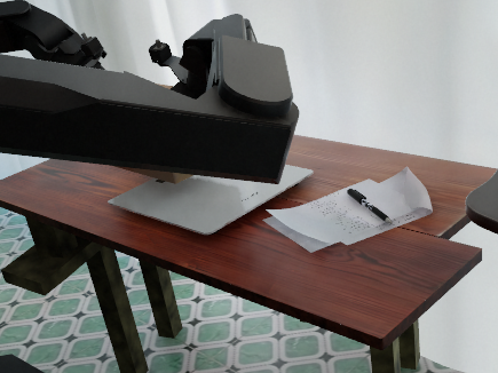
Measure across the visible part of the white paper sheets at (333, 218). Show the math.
Physical size ≈ 24.0 cm
Edges: (283, 234), (426, 191)
Size in the image = √((426 - 283)² + (234 - 191)²) = 149 px
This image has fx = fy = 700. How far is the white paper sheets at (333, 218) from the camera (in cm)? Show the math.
Distance = focal length · physical size / size in the image = 700 · 24.0 / 149 = 112.8 cm
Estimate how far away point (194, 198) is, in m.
1.201
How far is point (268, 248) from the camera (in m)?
1.050
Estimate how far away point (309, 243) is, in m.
1.047
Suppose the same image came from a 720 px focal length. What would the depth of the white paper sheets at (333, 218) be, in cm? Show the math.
Distance = focal length · physical size / size in the image = 720 · 24.0 / 149 = 116.0 cm
